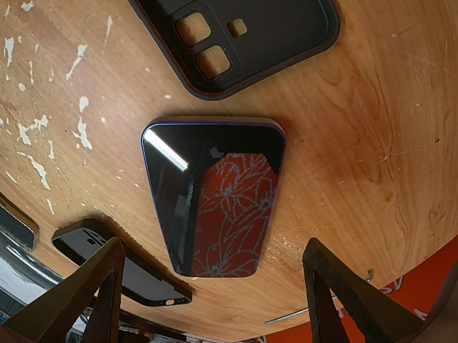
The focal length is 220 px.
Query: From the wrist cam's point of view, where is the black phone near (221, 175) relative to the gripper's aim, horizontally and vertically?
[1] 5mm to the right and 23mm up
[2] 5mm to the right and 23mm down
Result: 1
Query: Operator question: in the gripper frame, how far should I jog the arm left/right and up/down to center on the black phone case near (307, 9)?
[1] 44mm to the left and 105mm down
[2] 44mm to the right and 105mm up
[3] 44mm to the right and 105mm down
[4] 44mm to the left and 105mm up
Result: 2
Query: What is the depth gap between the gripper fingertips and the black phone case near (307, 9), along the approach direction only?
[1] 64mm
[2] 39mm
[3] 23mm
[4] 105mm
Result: 2
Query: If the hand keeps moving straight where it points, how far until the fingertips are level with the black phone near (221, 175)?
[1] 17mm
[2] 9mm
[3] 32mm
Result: 3
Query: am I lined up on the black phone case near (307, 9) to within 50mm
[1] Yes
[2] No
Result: 2
